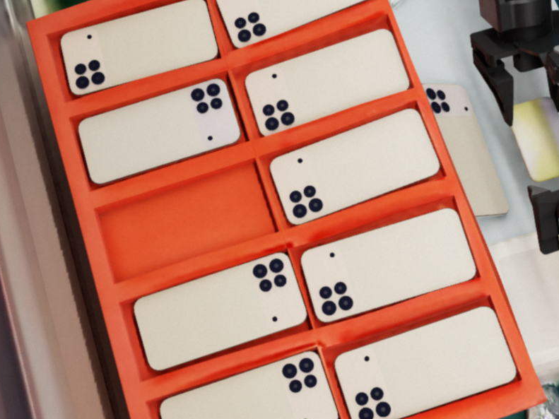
[request] i need the depth for point <168, 303>
Round it. Write numbers in words.
[reply] One hundred centimetres
[request] In terms of distance to the camera, which is greater: point <453, 41> or the cream-white phone at <298, 184>?
[reply] Point <453, 41>
[request] Give the depth of point <285, 167> relative to the camera. Round it. Write numbers in words.
[reply] One hundred three centimetres
[request] What's the camera depth reading for point <509, 347>? Round it. Write numbers in words.
[reply] Ninety-five centimetres
[request] How far into the scene is point <251, 191>, counting from the camera? Round it. Write numbers in words.
[reply] One hundred four centimetres
[request] Next, the distance between the cream-white phone at <298, 184> and point <168, 303>. Round it. Write numbers in words.
[reply] Eighteen centimetres
